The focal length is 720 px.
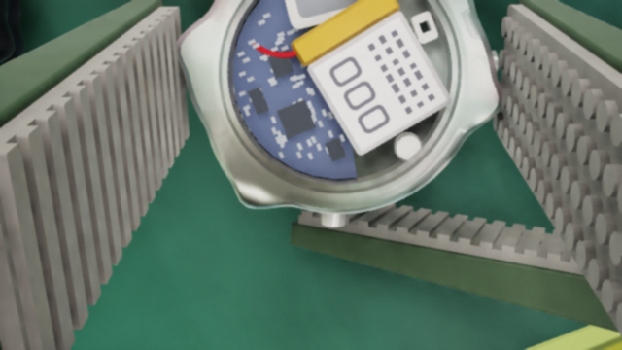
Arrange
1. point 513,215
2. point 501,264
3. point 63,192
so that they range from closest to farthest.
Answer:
1. point 63,192
2. point 501,264
3. point 513,215

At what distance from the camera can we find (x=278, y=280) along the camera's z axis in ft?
0.603

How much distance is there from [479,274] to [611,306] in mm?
73

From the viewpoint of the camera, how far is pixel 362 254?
15.0cm

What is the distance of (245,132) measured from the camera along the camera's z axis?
11.6 centimetres

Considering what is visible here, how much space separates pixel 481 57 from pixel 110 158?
60 mm

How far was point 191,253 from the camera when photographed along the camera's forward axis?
18.3 centimetres

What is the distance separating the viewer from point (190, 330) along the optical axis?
18.7 cm

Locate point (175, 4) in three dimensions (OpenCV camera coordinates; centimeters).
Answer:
(-3.2, -4.1, 17.2)

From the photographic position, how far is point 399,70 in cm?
11.2

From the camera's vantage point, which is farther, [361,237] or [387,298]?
[387,298]

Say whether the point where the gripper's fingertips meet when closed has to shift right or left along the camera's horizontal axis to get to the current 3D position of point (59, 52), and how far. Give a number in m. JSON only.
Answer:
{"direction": "left", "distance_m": 0.033}

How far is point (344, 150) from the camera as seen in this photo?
11.7 centimetres

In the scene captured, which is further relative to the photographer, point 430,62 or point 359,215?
point 359,215

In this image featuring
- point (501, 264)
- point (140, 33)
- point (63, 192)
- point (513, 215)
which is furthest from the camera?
point (513, 215)

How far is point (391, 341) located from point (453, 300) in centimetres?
1.9

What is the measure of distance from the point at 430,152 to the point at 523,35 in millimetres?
23

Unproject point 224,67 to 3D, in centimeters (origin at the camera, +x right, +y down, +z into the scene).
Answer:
(-1.4, -1.7, 11.4)

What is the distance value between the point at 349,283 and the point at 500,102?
0.083 meters

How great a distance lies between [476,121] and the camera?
0.113 meters

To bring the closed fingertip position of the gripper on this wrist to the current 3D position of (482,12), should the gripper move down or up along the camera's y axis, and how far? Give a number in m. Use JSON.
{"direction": "up", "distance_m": 0.021}

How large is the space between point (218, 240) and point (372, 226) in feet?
0.159

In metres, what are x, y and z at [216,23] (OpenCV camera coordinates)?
(-0.015, -0.023, 0.111)

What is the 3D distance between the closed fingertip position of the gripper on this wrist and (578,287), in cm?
6.1

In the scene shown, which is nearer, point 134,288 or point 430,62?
point 430,62

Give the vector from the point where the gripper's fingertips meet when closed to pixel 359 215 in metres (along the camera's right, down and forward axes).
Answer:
(0.006, 0.026, 0.037)

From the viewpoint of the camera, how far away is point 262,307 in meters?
0.185
